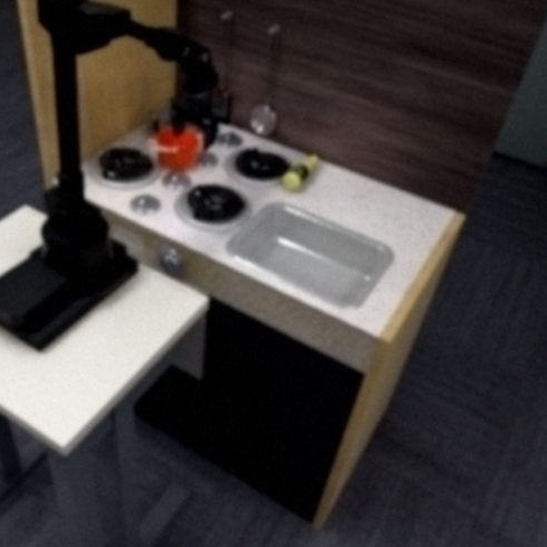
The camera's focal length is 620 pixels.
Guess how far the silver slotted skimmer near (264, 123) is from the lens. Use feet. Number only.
4.2

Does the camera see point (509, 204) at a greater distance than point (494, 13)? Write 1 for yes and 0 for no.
1

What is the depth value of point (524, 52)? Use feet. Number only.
3.2

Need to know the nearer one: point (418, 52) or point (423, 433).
point (418, 52)

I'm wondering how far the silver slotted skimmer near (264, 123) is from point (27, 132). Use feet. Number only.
4.7

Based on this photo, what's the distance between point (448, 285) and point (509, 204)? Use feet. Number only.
1.9

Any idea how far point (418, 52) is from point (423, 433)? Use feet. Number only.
3.0

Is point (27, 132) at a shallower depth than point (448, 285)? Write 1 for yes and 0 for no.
0

